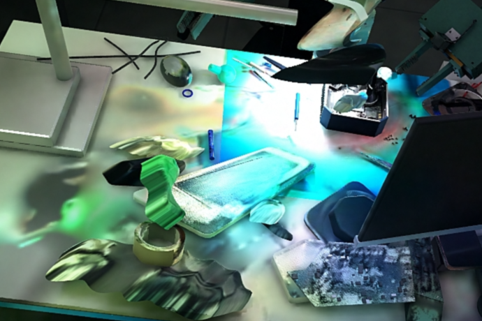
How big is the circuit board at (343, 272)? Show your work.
Actual size ≈ 20.2 cm
Opposite edges: (290, 276), (412, 269)
Apparent size = sqrt((412 - 290)^2 + (276 - 269)^2) = 122 px
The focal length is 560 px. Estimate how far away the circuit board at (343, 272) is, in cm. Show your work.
Depth = focal length * actual size / apparent size = 560 * 20.2 / 122 = 92.7 cm
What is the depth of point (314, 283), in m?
0.868
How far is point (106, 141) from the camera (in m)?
1.014
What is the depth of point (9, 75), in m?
1.018
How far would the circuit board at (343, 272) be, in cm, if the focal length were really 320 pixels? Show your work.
Depth = focal length * actual size / apparent size = 320 * 20.2 / 122 = 53.0 cm
